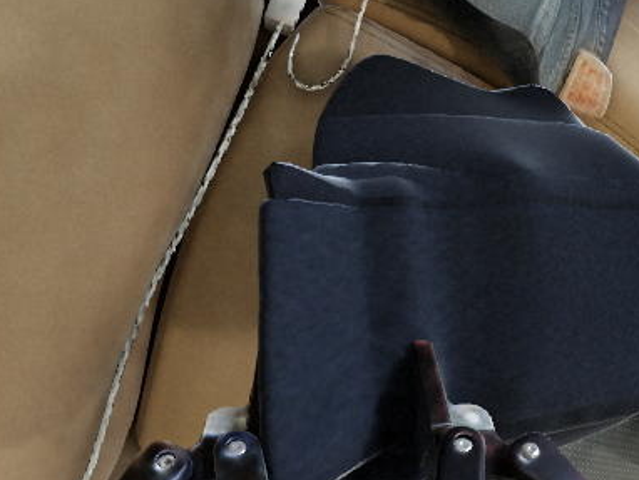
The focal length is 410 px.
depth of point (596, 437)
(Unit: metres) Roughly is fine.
0.99 metres

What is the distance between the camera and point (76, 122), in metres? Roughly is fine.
0.13 metres

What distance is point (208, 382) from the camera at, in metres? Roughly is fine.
0.39 metres

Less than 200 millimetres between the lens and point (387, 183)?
yes

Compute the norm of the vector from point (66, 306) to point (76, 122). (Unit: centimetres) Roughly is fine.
9 centimetres

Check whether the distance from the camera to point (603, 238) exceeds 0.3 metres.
no

